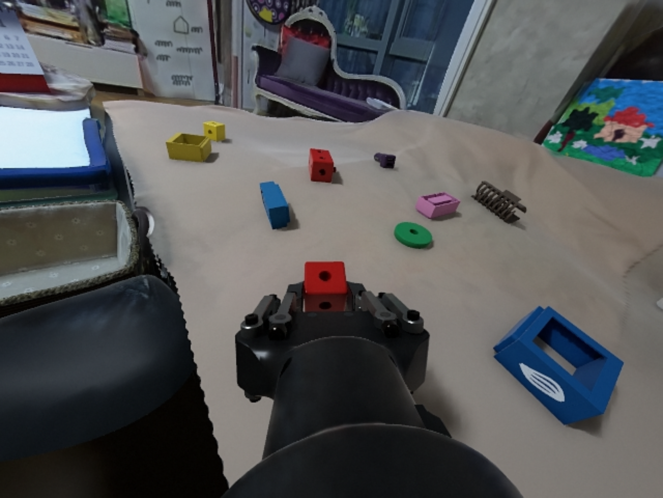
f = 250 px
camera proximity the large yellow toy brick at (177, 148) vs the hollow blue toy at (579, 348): hollow blue toy
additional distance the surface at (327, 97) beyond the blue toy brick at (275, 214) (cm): 155.3
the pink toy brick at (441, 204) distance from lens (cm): 36.7
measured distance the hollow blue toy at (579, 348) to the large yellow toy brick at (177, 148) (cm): 62.3
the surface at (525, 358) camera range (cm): 19.1
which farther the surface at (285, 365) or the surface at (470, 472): surface at (285, 365)
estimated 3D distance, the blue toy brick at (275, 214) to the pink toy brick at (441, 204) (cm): 24.0
